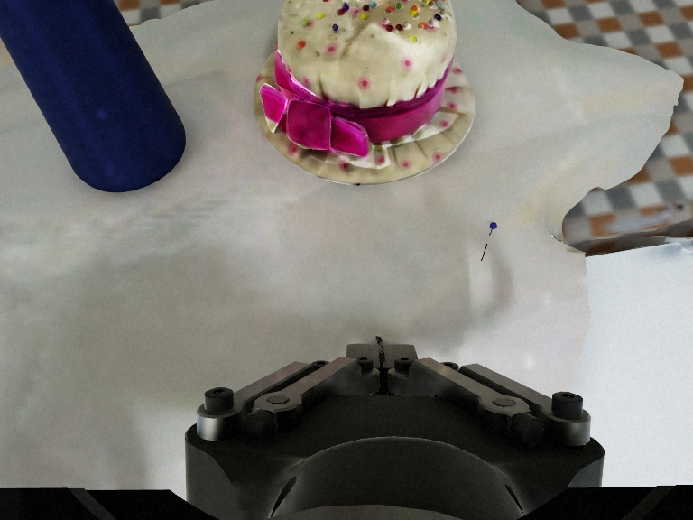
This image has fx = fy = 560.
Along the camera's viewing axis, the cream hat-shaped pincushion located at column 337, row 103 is 26 centimeters out.
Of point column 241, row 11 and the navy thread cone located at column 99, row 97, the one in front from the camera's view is the navy thread cone located at column 99, row 97.
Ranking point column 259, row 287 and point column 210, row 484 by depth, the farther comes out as point column 259, row 287.
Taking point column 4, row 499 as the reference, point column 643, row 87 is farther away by 32 centimeters.
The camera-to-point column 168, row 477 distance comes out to 24 centimeters.
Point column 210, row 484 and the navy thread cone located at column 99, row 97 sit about 19 centimeters from each other.
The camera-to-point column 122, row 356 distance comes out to 27 centimeters.
